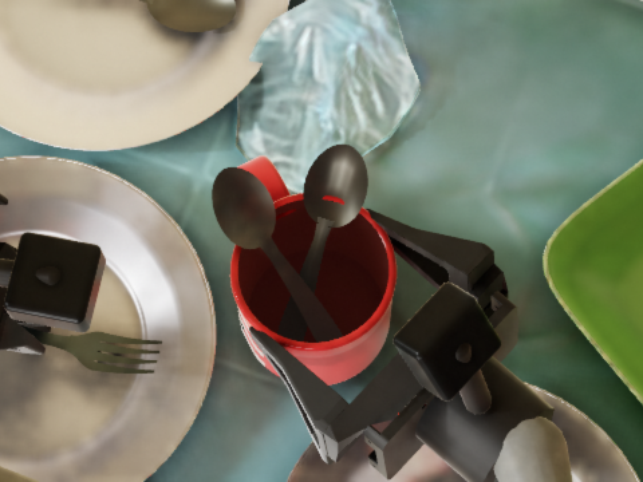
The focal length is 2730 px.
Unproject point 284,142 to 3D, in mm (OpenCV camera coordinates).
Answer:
(-21, -55, 1529)

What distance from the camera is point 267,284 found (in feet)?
4.956

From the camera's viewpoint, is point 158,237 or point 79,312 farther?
point 158,237

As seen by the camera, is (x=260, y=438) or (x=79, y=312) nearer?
(x=79, y=312)

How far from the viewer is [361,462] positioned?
1.469 meters

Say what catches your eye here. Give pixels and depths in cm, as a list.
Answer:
- metal spoon (248,216): 143.0 cm
- metal fork (91,340): 148.9 cm

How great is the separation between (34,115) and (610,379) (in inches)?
13.94

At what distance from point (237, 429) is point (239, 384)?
0.98 inches

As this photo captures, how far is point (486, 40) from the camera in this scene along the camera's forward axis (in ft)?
5.134

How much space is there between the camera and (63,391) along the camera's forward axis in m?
1.504

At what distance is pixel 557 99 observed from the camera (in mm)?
1554

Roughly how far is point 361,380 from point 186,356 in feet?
0.319

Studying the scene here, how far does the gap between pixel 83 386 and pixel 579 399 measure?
273 millimetres

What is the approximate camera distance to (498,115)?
1.551m

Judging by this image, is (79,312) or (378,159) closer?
(79,312)

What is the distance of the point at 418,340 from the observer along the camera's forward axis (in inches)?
51.31

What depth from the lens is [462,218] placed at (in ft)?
5.030

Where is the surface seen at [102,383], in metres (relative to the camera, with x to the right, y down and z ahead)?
(-0.121, 0.079, 1.505)
